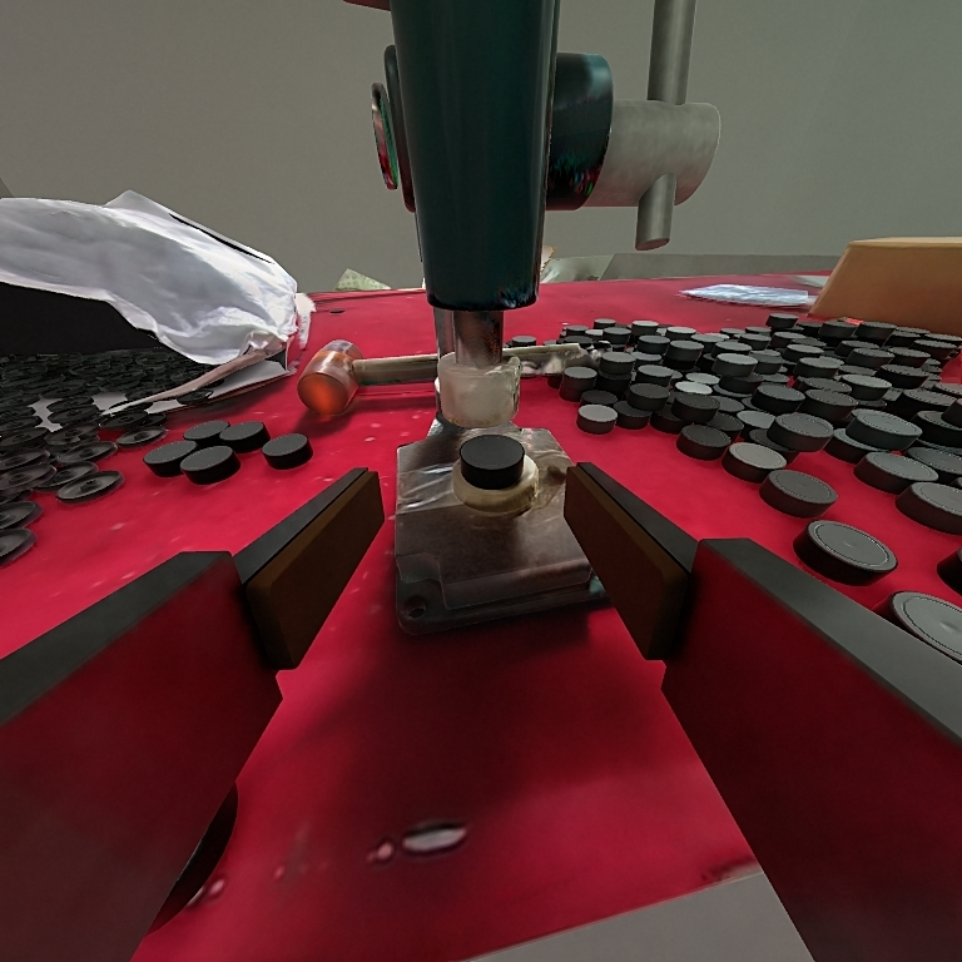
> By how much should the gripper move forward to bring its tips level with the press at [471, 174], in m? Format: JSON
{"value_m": 0.032}
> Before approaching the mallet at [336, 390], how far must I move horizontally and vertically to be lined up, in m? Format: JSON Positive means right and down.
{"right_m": -0.135, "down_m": -0.011}
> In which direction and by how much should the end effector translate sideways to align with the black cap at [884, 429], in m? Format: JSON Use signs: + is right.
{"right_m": 0.299}
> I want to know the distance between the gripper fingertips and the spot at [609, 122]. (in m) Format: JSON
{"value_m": 0.129}
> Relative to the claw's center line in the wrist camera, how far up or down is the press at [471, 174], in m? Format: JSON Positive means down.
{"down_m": -0.083}
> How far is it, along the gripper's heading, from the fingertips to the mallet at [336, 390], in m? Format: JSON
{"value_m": 0.234}
